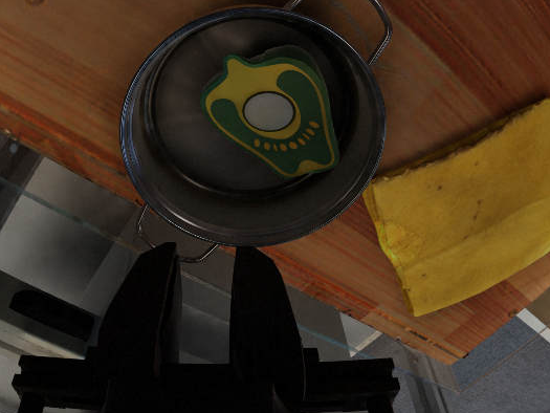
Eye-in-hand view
TCP to the green block along tool axis ... 5.2 cm.
the green block horizontal offset from tool tip ... Right by 2.7 cm.
the yellow towel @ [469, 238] distance (gripper tips) ... 16.4 cm.
forward distance from fingertips along the tool axis to point [118, 263] ... 31.3 cm.
point [118, 263] offset left or right of the jaws ... Left by 12.5 cm.
